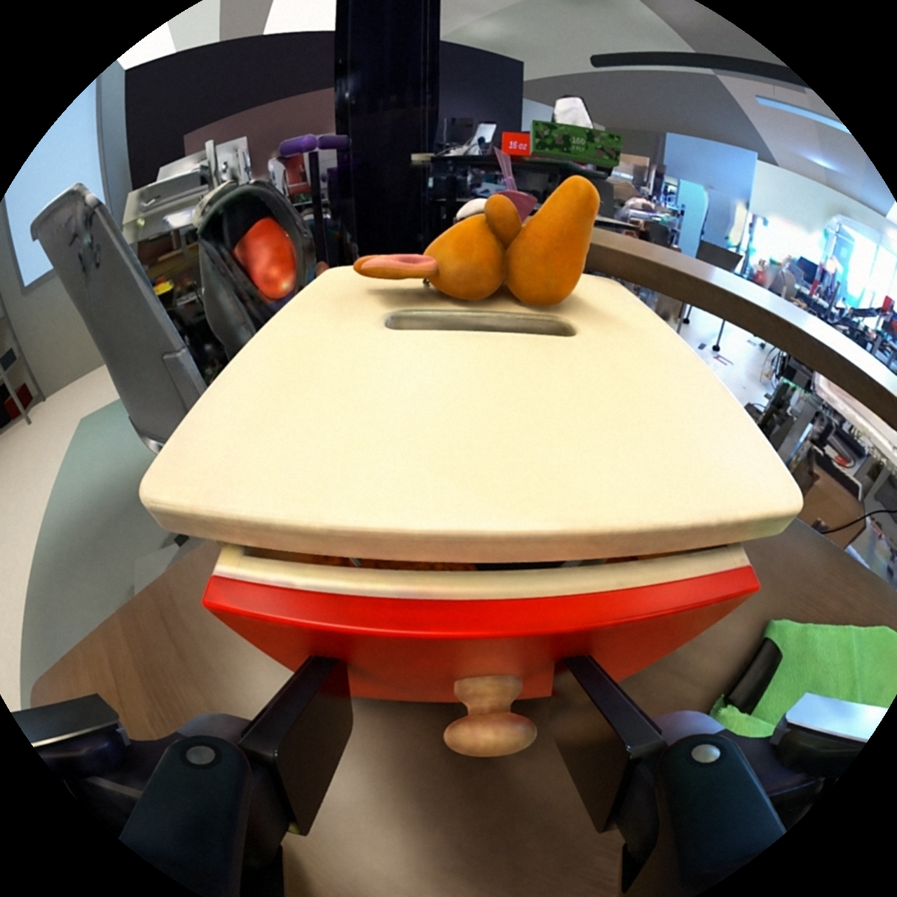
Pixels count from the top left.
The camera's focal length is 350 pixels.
To point right at the orange toy located at <476, 249>, I need to shift 8 mm to the right and 120 mm up.
The left/right gap between the gripper fingers and the spot at <417, 303> measures 11 mm to the left.
Taken left-right from the claw, the spot at <401, 805> is located 18 mm to the left.
In the wrist camera view, aligning the jaws with the spot at <675, 293> takes a move of 112 mm to the right and 142 mm up.
